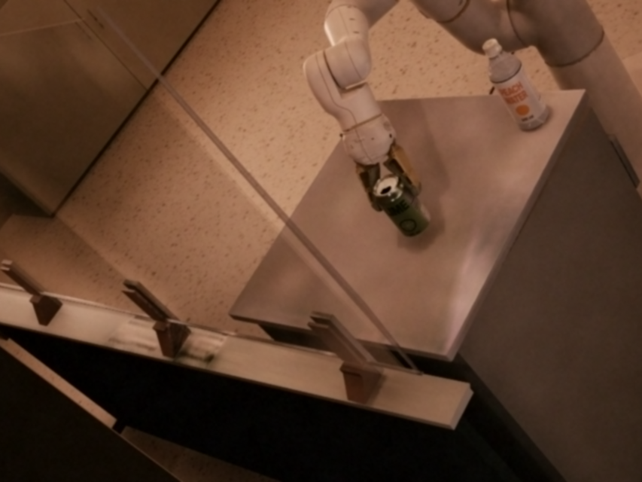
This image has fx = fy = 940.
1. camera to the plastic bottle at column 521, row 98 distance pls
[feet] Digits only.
5.8
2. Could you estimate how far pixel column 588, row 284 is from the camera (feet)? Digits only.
6.0
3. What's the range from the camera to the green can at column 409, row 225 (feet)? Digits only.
5.7
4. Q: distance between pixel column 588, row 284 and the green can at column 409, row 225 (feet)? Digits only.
1.3
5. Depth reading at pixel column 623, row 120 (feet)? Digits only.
7.6
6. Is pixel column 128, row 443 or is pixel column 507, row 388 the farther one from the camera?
pixel column 507, row 388
